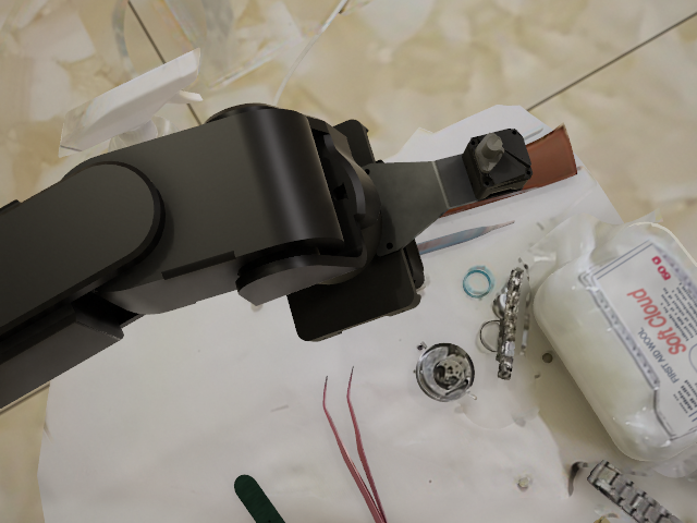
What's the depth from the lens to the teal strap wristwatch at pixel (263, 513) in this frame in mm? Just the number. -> 532
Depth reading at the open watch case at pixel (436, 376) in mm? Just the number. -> 542
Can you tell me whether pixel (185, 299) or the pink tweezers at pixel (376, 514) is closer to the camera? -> pixel (185, 299)
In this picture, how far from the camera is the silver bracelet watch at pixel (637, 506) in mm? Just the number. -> 519
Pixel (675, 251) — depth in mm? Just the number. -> 517
